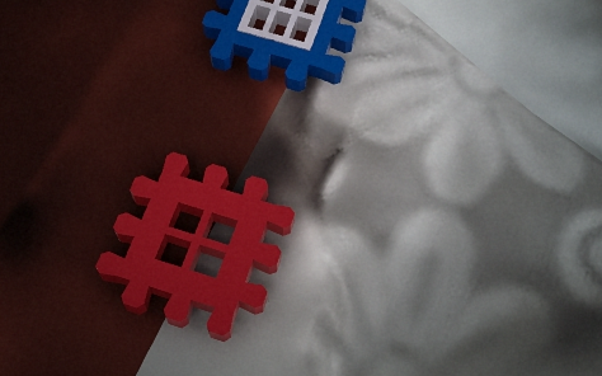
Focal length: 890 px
Query: Where along the depth axis is the red block at (212, 299), counting from the camera (cm)? Roughly is fine.
Result: 25 centimeters
Query: What depth does the camera see the blue block at (329, 13) at (cm)? Roughly is fine.
Result: 29 centimeters
Query: At what distance from the camera does point (188, 371) appear (cm)? Roughly is fine.
Result: 24 centimeters
